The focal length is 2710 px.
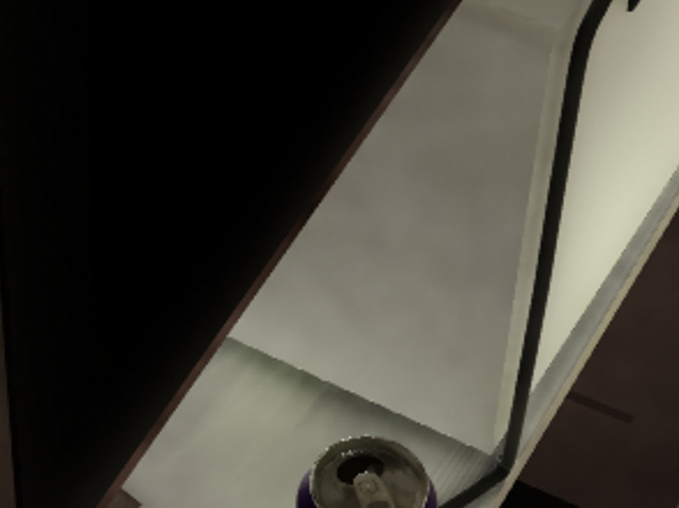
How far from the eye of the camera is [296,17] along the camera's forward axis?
776 mm

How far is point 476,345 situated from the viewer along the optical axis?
1.325 m

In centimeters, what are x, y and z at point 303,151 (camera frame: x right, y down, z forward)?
(-1.1, -3.1, 83.1)

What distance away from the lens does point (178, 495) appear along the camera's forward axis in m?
1.376

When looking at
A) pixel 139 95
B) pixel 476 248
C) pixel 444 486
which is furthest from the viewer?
pixel 444 486

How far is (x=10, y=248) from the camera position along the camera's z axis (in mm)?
643

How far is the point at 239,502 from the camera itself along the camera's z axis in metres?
1.375

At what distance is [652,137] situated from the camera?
4.671 ft

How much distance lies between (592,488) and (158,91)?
65.60 inches

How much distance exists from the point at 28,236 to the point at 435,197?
626 mm

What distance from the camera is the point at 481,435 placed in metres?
1.372

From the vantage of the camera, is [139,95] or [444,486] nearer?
[139,95]

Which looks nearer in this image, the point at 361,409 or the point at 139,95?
the point at 139,95

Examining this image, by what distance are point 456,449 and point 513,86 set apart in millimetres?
276

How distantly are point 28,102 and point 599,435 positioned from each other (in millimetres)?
1776

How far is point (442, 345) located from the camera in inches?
52.67

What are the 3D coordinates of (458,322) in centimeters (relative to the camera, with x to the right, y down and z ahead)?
(5.8, 3.3, 131.9)
